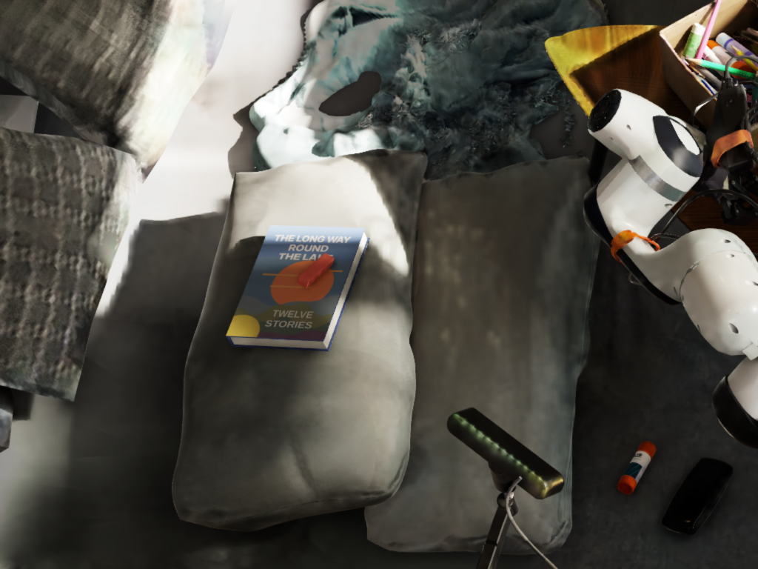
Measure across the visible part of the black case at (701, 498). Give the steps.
Physical span ≈ 6.6 cm
Edges: (680, 485), (714, 507)
Apparent span = √((714 − 680)² + (507 − 485)²) = 40 px
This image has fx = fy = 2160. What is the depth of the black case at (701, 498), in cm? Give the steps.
Distance = focal length × physical span ÷ apparent span = 2160 × 6.6 ÷ 40 = 356.4 cm
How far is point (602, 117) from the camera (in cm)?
305.4
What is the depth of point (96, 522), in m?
3.676
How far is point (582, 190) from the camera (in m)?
3.670
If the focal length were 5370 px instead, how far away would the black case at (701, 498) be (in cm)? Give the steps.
Distance = focal length × physical span ÷ apparent span = 5370 × 6.6 ÷ 40 = 886.0 cm
